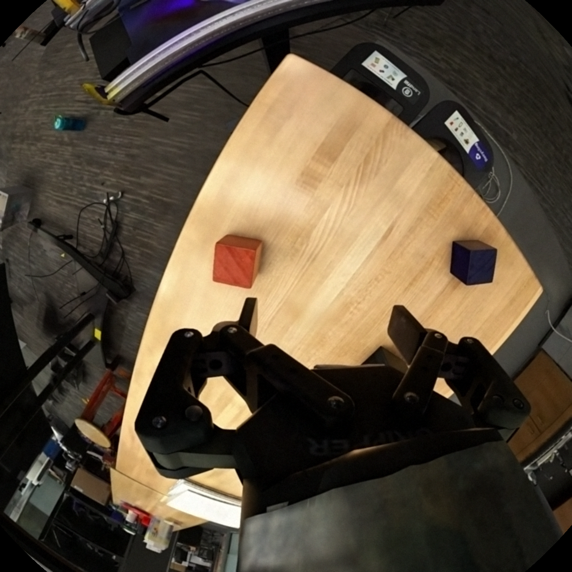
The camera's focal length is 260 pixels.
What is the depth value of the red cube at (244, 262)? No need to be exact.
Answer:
Maybe 0.29 m.
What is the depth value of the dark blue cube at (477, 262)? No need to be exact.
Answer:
Maybe 0.27 m.
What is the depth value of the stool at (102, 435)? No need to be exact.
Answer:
Maybe 1.26 m.
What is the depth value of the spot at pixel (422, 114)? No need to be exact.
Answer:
Maybe 1.00 m.
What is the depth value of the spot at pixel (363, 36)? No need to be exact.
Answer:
Maybe 0.84 m.
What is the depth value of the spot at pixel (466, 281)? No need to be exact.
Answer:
Maybe 0.28 m.
